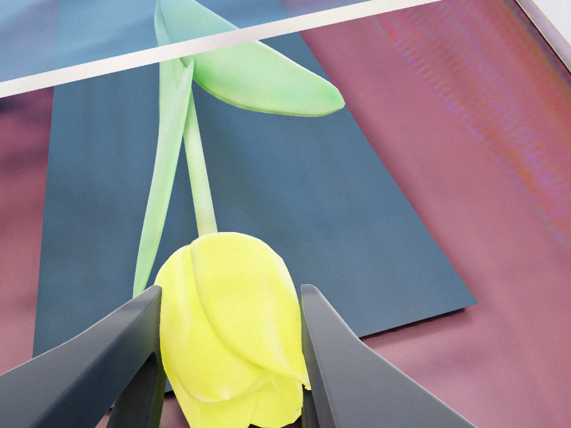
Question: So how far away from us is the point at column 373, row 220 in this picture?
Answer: Somewhere near 0.169 m.

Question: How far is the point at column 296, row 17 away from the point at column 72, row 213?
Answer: It's about 0.117 m.

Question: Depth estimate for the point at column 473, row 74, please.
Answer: It's 0.216 m away.

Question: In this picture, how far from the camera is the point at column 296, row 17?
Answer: About 0.082 m from the camera.

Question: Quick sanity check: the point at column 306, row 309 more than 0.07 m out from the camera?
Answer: Yes

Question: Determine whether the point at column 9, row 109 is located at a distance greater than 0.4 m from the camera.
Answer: No

